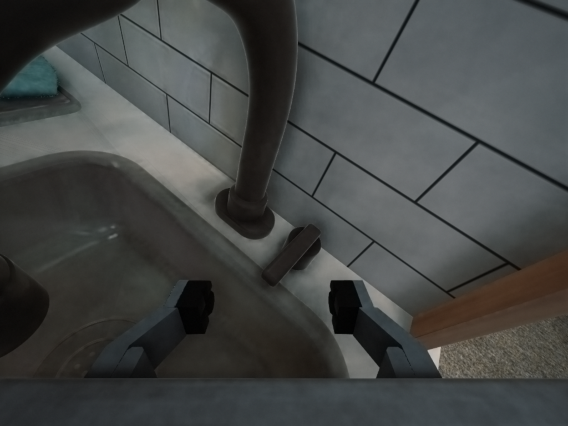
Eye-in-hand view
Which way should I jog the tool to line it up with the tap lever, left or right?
right
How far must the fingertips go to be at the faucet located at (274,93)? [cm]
approximately 8.8 cm
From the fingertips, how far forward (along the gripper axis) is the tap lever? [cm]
approximately 1.9 cm
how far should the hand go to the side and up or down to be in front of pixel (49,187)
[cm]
14.6 cm to the left / 3.1 cm up
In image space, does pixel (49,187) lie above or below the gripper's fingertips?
above
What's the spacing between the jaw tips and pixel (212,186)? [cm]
approximately 10.1 cm
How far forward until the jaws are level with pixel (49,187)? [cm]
approximately 5.5 cm
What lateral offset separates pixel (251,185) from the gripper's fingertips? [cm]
1.3 cm to the left
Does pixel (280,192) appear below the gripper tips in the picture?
no
